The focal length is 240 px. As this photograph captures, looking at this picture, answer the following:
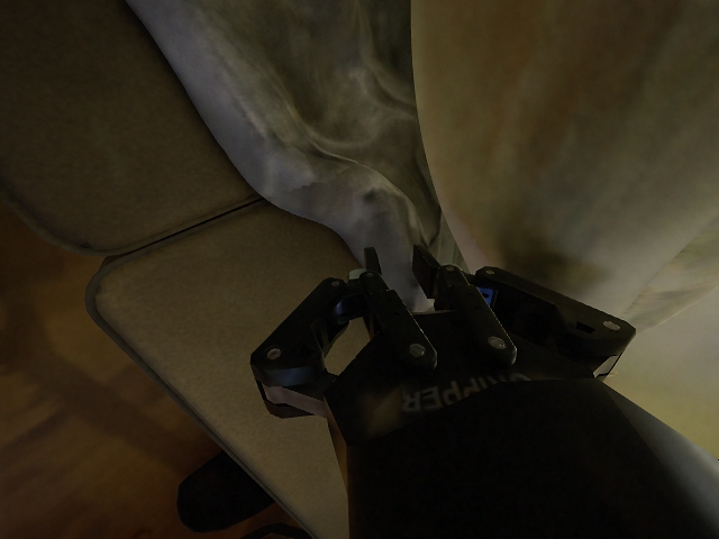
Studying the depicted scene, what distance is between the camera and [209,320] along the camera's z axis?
0.746 ft

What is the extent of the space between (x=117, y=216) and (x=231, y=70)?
0.137m

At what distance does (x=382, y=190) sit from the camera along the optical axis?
0.246 meters

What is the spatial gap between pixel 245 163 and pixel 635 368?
1.141 m

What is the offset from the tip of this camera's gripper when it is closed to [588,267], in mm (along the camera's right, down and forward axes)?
(67, 7, -76)

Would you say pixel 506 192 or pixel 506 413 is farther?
pixel 506 192

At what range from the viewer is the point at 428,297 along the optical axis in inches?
5.66

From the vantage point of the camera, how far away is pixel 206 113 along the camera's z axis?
19.3 centimetres

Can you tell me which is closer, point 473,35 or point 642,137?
point 642,137

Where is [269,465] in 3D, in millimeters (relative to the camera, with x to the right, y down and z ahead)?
(-110, 239, 295)

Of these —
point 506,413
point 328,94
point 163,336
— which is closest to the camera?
point 506,413

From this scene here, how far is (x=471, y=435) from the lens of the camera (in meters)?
0.039

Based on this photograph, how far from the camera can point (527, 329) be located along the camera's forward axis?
112 mm

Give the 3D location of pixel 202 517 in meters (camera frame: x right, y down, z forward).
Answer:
(-0.416, 0.658, 0.642)

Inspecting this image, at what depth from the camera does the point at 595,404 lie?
1.55 inches

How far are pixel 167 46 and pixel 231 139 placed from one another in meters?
0.062

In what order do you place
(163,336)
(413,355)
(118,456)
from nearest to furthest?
(413,355) → (163,336) → (118,456)

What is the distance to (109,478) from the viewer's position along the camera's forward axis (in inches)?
21.69

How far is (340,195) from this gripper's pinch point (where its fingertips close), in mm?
102

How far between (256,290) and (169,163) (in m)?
0.129

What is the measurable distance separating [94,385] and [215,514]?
482 millimetres

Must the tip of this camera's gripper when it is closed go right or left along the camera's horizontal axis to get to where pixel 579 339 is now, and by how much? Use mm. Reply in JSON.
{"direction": "right", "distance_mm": 51}

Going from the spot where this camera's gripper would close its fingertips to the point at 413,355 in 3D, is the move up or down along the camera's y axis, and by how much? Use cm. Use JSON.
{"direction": "down", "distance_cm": 3.4}

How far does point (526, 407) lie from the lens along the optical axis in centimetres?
3.9

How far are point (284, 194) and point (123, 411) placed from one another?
69.1 cm

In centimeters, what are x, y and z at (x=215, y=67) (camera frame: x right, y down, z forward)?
(-10.0, -13.9, 16.7)
